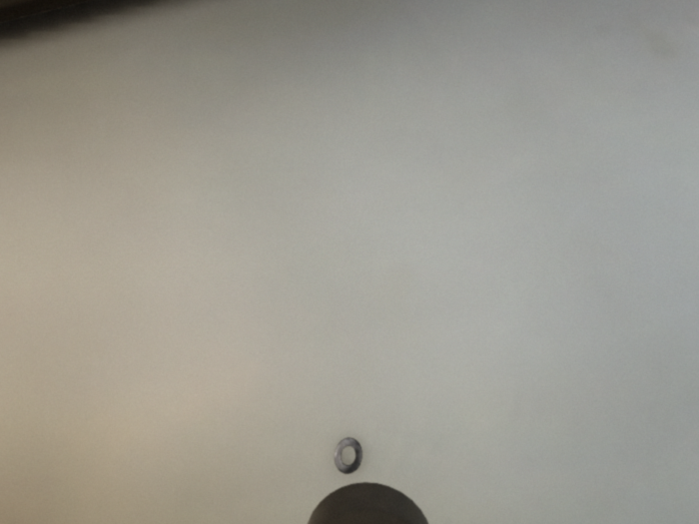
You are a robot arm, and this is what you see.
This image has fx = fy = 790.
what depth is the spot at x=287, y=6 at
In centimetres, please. About 37.9 centimeters.
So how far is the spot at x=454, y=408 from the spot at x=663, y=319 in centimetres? About 9.7 centimeters.
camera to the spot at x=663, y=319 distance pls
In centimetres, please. About 34.7 centimeters.
